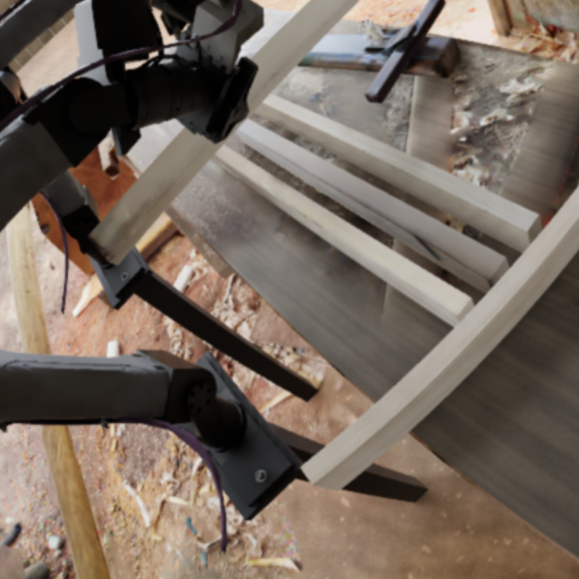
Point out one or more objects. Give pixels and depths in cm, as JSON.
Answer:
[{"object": "yellow brown pole", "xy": [83, 521], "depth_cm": 128.3}, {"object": "pale wood plank", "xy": [489, 212], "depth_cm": 49.1}]

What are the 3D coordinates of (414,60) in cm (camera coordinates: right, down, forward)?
(20.4, -36.4, 70.5)

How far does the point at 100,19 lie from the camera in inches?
13.60

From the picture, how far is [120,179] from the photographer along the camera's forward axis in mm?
2108

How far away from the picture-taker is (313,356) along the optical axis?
1548 millimetres

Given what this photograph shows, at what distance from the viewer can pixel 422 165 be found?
567 mm

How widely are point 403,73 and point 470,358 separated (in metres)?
0.53

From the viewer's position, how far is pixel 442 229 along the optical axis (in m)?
0.52

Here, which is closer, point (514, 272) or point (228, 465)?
point (514, 272)

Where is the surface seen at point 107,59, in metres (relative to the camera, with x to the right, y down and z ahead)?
(-0.143, -0.167, 0.324)

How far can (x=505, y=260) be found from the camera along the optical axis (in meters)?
0.47

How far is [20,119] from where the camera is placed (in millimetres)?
321

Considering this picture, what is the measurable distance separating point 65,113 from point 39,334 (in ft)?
4.71

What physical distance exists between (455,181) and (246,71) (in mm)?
268

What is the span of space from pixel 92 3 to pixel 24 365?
30.8 cm

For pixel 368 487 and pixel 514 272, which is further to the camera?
pixel 368 487

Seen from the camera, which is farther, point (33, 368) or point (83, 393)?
point (83, 393)

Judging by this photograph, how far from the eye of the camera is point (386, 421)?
44.6 cm
